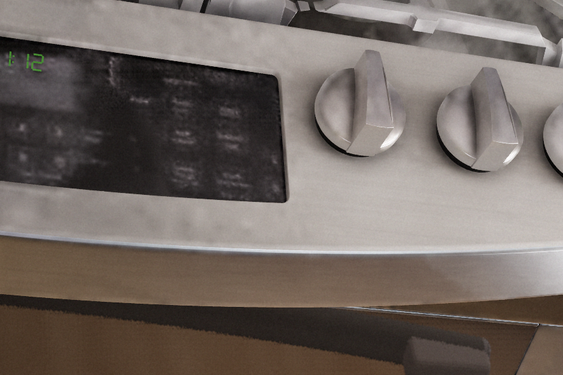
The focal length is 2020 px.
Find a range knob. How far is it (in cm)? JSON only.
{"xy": [366, 95], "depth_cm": 108.1}
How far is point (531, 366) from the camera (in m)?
1.229
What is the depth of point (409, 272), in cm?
108.7
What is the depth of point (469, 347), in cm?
120.8
